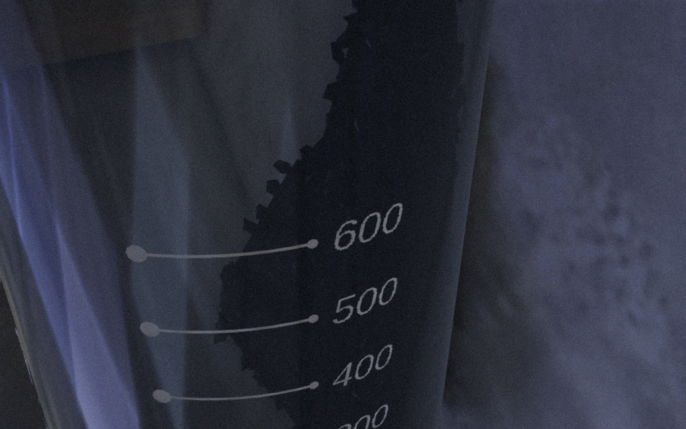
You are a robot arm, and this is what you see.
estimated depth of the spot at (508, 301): 0.164 m.
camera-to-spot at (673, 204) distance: 0.124 m.
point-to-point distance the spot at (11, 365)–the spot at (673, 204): 0.228 m.
